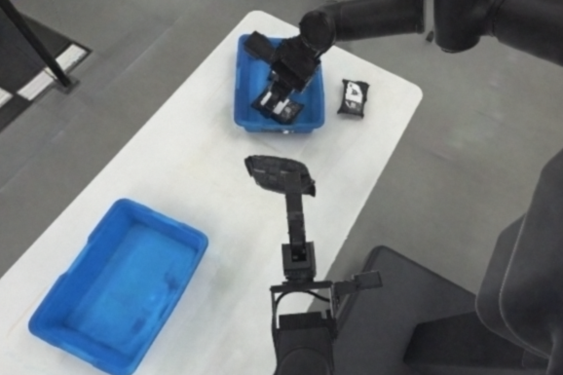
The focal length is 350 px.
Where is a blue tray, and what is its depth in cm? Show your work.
Pixel: (132, 275)
Opposite edges: (76, 257), (169, 316)
Size in the image = √((169 − 76)² + (316 − 257)²) = 110 px
Actual size ≈ 24.3 cm
Depth = focal length × actual size ÷ size in the image = 350 × 24.3 ÷ 110 = 77.3 cm
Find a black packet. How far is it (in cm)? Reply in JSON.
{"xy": [266, 167], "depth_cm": 59.4}
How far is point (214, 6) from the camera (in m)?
2.22
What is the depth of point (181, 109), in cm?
100.8
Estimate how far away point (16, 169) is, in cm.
169.2
